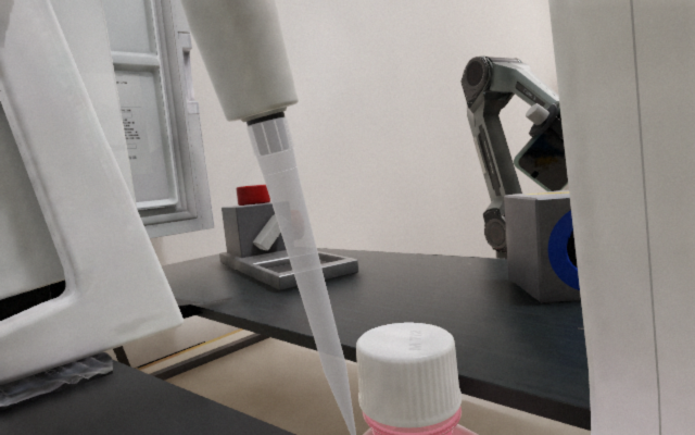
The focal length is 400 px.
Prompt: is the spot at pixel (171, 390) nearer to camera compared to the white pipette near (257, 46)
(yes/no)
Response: No.

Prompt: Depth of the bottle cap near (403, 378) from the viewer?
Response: 5.6 inches.

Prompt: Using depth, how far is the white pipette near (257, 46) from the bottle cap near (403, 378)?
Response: 5.2 inches.

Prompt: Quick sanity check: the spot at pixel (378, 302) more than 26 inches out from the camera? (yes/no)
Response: No.

